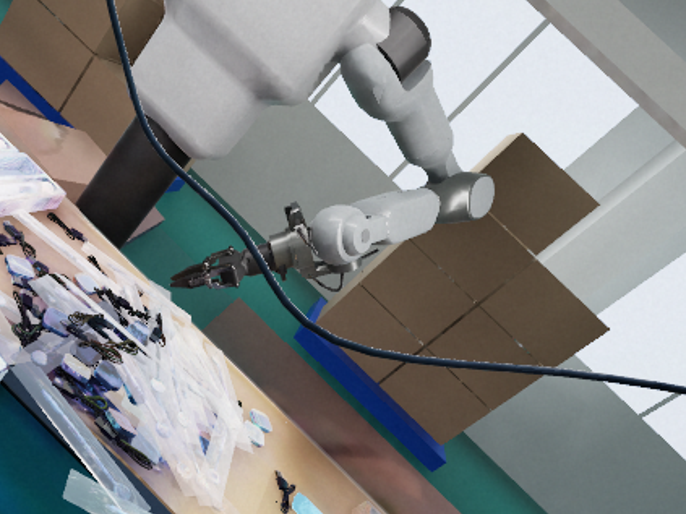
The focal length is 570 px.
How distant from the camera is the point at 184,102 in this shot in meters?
0.984

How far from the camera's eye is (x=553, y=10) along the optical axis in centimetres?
48.7

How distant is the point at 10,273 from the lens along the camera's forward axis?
68.2 cm

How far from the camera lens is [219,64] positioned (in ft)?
3.187

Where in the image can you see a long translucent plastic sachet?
[72, 427]
